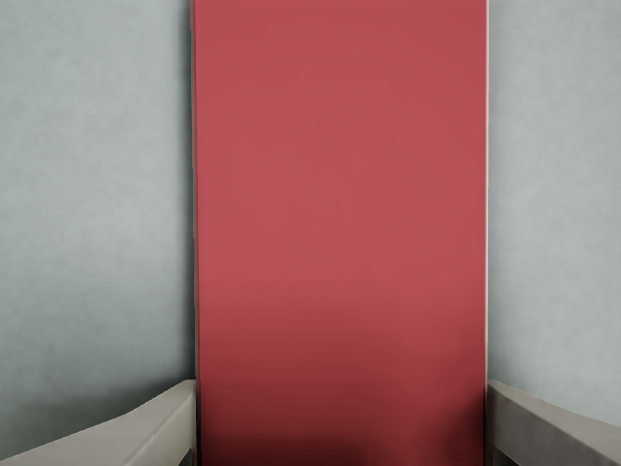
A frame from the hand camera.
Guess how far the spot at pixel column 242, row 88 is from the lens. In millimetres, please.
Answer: roughly 152 millimetres
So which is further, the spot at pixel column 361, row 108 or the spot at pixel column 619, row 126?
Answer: the spot at pixel column 619, row 126
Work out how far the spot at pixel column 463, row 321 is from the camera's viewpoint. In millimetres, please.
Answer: roughly 155 millimetres
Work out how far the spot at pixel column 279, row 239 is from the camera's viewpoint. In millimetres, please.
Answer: roughly 153 millimetres
